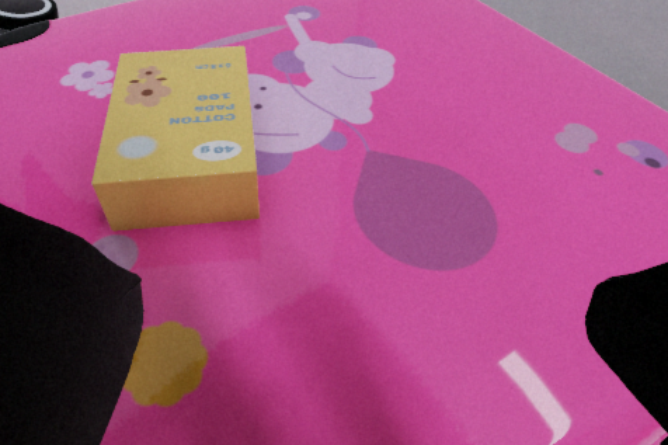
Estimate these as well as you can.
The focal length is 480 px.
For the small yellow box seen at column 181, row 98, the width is 6.5 cm.
